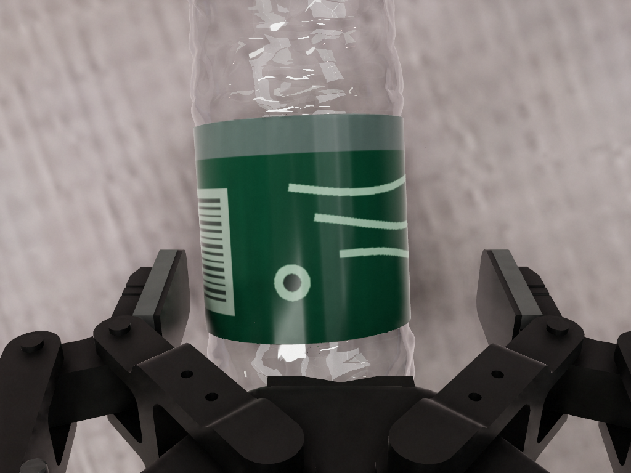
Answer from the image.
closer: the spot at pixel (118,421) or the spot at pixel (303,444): the spot at pixel (303,444)
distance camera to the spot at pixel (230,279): 184 mm
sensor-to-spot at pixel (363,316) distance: 181 mm
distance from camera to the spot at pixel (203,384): 138 mm
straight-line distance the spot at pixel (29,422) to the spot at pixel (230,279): 63 mm
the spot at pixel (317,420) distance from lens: 138 mm
